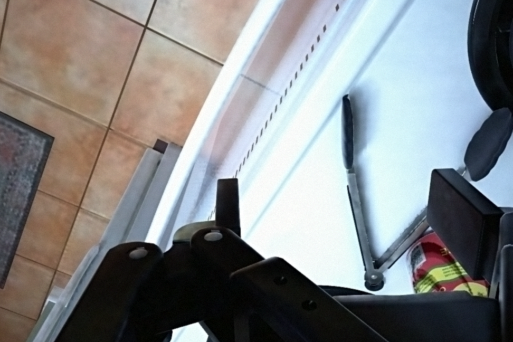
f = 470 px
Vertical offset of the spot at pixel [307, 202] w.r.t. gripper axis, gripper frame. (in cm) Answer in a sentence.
It's 10.3 cm down.
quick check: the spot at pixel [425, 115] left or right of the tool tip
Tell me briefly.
Right, as far as I can tell.
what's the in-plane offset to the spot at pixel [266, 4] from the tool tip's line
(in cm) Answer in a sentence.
I'd say 0.8 cm left and 5.2 cm up.
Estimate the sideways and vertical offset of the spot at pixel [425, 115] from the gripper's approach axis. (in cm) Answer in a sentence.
The gripper should go 10.4 cm right and 2.1 cm down.
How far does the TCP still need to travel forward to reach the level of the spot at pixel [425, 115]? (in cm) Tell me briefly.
Estimated 16.7 cm.
